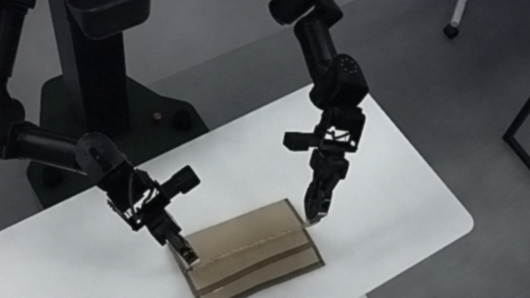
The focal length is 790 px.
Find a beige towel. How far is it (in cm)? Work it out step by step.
Position in the image: (266, 232)
Edges: (185, 279), (306, 229)
Size in the image = sqrt((306 - 185)^2 + (279 - 229)^2) = 131 px
Real size: about 33.0 cm
Distance from the camera = focal length * real size / size in the image = 790 * 33.0 / 131 = 199.0 cm
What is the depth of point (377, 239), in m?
2.010
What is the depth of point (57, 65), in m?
3.140
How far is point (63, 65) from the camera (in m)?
2.428
